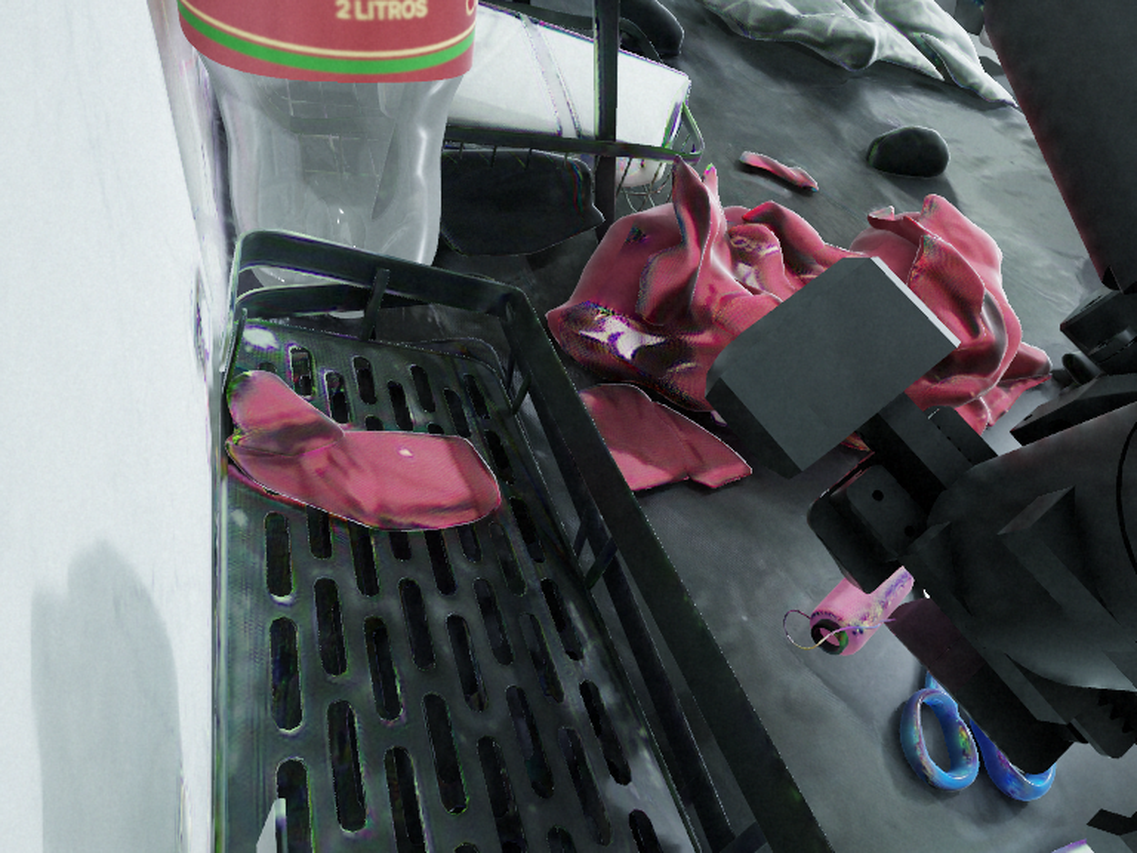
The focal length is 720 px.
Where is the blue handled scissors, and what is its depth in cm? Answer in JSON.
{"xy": [915, 756], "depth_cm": 28.6}
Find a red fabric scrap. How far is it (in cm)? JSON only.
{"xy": [268, 419], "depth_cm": 25.9}
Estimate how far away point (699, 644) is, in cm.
21.5
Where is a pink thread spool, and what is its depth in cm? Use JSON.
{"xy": [847, 636], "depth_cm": 25.5}
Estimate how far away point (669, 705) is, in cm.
23.9
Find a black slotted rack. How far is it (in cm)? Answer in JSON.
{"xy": [718, 840], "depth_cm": 21.9}
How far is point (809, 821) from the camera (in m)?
0.178
